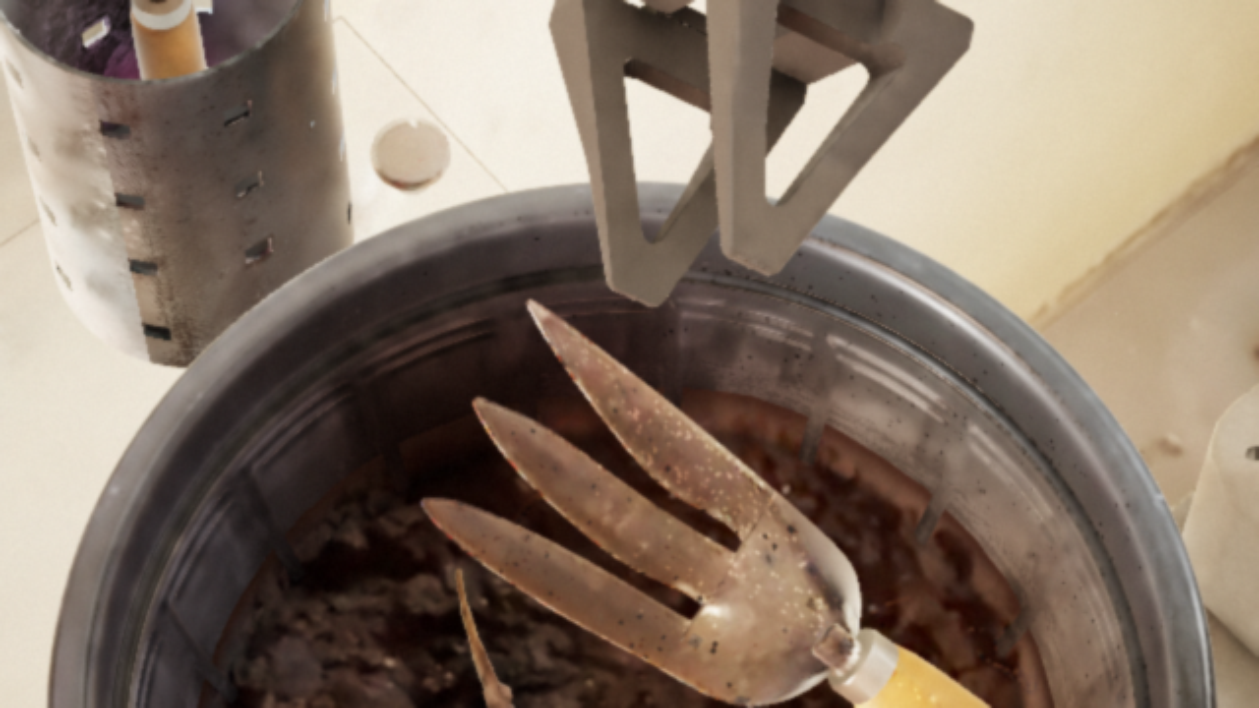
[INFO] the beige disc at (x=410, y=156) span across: 2.8 centimetres.
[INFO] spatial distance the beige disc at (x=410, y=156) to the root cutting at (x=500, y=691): 23.6 centimetres.
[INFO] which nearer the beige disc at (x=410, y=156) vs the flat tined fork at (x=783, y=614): The flat tined fork.
